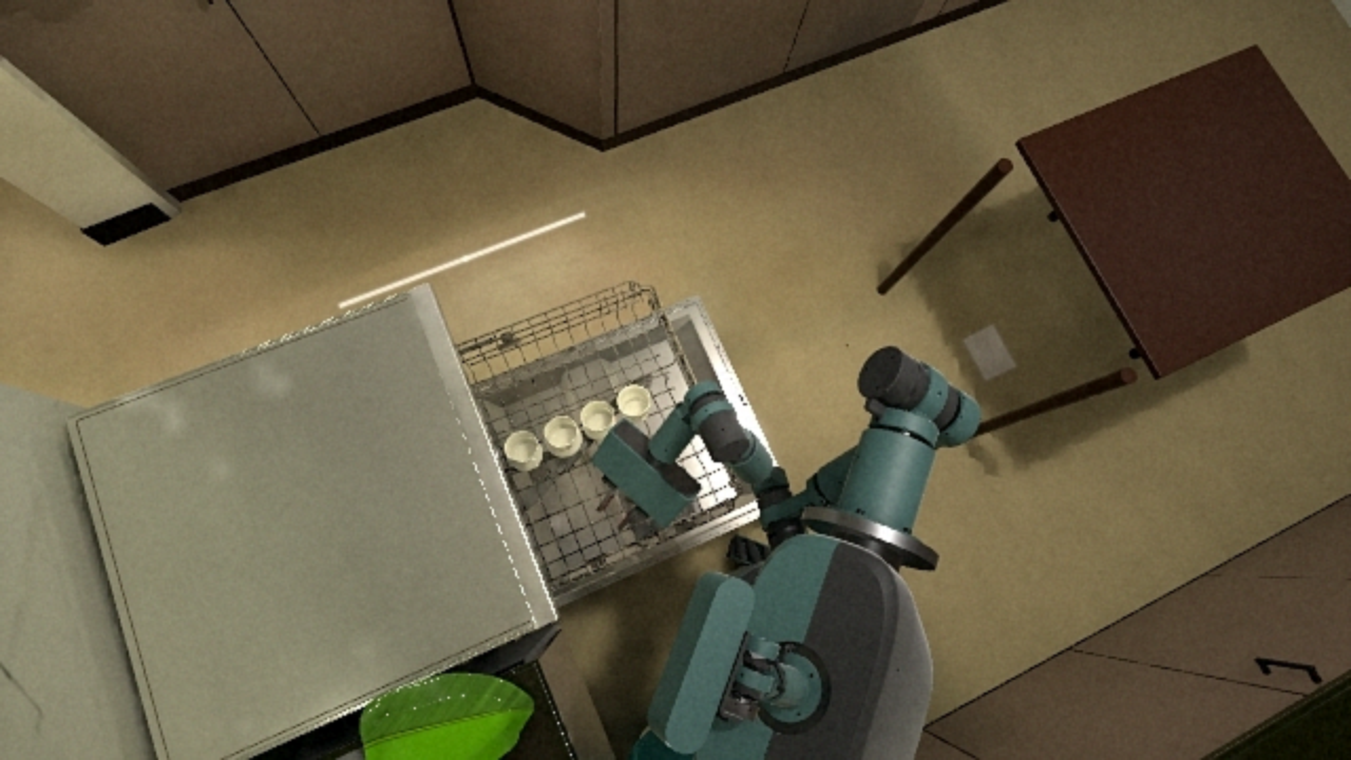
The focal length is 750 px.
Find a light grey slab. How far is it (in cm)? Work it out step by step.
Position in the image: (279, 596)
Endpoints: (116, 602), (499, 460)
Apparent size = √((499 − 116)² + (602 − 460)²) = 408 px
Real size ≈ 59.3 cm
Depth = focal length × real size / apparent size = 750 × 59.3 / 408 = 109.0 cm
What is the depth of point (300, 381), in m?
1.203
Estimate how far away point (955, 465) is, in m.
2.122
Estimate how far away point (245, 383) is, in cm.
119.6
